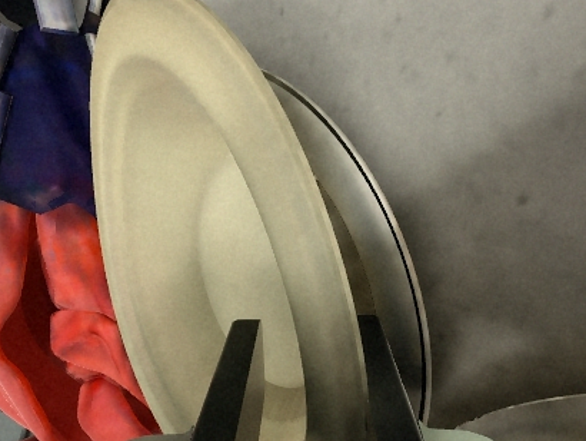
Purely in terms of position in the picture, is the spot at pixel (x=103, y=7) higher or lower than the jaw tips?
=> Higher.
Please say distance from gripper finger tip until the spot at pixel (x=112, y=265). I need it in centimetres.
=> About 12.3 cm.
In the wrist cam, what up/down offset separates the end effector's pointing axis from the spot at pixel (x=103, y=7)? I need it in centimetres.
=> Up 9.6 cm.
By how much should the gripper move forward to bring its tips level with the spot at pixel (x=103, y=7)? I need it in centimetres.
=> About 13.0 cm.
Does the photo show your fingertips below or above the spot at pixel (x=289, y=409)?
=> Above.
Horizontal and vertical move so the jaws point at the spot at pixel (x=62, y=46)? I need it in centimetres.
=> Left 11.5 cm, up 8.0 cm.
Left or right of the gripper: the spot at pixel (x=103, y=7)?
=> Left.
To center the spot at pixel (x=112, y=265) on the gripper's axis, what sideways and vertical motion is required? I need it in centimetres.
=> Left 9.0 cm, down 1.4 cm.
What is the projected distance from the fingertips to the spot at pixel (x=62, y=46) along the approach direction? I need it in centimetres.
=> About 12.7 cm.
